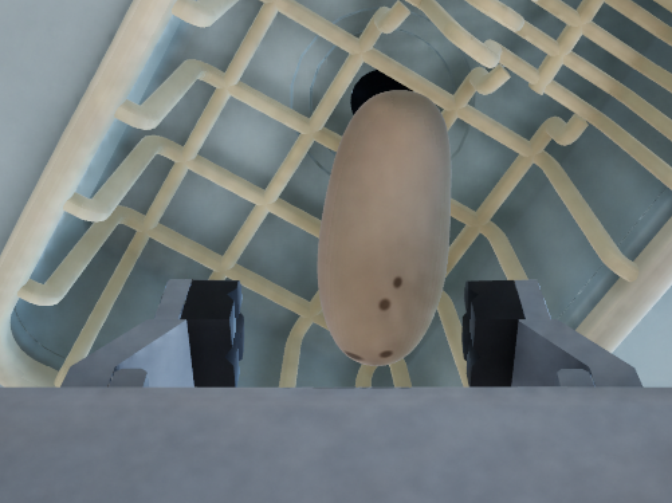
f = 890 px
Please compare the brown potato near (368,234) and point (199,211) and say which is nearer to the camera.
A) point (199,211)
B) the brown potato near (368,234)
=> B) the brown potato near (368,234)
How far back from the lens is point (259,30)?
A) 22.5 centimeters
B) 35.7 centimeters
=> A) 22.5 centimeters
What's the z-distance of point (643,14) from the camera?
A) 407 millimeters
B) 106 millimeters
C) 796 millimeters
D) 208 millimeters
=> D) 208 millimeters
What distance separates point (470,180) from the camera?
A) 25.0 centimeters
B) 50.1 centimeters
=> A) 25.0 centimeters
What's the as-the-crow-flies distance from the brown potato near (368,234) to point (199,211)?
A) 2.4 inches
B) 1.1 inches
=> A) 2.4 inches
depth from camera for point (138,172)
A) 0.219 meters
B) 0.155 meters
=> A) 0.219 meters
